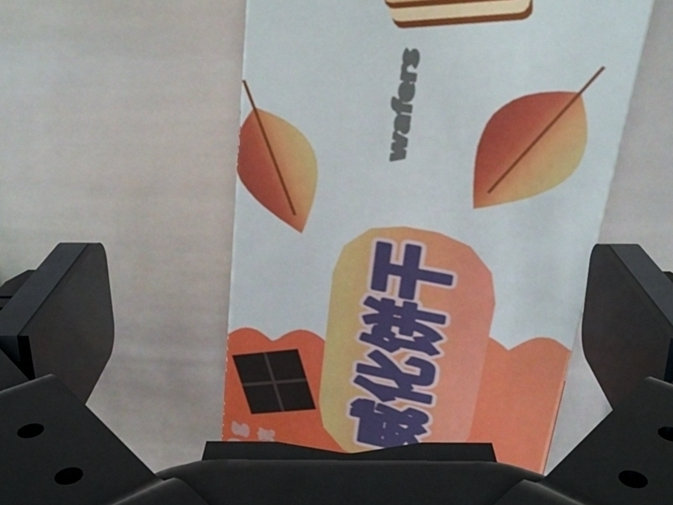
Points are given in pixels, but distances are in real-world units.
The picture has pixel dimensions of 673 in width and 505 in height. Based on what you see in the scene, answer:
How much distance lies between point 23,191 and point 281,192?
0.12 metres

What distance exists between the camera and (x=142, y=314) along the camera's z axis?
285mm

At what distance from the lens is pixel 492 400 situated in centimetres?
20.4

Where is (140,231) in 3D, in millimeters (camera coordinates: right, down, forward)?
(-64, -7, 272)

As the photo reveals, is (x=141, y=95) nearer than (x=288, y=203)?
No

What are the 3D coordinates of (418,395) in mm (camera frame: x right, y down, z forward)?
(20, 35, 208)

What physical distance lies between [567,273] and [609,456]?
11.4 centimetres

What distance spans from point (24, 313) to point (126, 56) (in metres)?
0.15

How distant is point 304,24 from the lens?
0.590 feet

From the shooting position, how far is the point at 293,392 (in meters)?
0.22

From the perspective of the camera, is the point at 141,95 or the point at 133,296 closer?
the point at 141,95

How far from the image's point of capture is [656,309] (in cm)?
11.8

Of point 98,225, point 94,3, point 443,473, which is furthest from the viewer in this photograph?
point 98,225

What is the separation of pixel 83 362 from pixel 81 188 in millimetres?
148

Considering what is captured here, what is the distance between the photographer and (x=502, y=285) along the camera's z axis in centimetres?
19.2

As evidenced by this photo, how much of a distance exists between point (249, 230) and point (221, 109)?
0.06 m

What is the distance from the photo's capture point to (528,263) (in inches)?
7.41

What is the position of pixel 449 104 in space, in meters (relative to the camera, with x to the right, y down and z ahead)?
(0.024, -0.032, 0.179)

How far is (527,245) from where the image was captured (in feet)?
0.61

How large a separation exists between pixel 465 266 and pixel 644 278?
0.218ft

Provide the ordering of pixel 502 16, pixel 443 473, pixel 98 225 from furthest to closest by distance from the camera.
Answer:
pixel 98 225 > pixel 502 16 > pixel 443 473

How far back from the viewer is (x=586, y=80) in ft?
0.56

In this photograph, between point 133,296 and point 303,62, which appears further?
point 133,296
